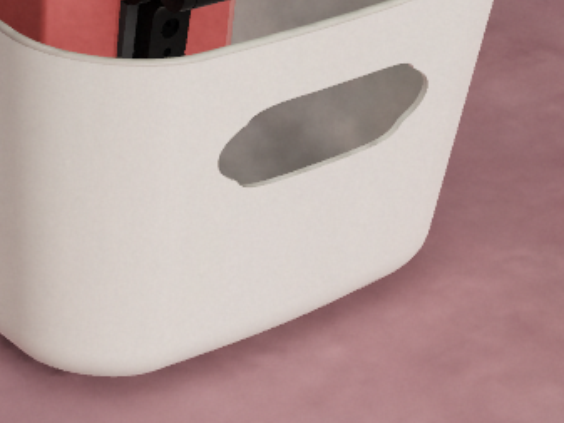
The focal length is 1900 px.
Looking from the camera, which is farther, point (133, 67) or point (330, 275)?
point (330, 275)

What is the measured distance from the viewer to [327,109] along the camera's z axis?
2.033ft

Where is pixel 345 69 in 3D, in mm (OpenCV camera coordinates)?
(17, -37, 497)

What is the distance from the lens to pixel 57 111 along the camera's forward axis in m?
0.464

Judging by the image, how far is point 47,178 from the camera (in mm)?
477

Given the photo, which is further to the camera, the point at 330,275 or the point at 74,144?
the point at 330,275

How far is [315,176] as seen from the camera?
51.4cm

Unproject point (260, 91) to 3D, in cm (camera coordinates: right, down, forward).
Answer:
(-0.5, -3.0, 48.0)

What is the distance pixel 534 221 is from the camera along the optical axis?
2.031ft

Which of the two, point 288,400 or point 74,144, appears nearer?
point 74,144

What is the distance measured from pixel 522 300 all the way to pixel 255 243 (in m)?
0.105

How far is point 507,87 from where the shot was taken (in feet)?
2.298

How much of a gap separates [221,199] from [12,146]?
0.056 meters

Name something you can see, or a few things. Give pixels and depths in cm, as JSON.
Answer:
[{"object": "white basket", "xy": [302, 184], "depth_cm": 51.2}]

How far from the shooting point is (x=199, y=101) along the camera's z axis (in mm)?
468

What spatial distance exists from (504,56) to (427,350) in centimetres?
20.3

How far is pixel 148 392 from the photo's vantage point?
1.709 feet

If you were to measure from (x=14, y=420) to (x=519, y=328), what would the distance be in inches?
6.11
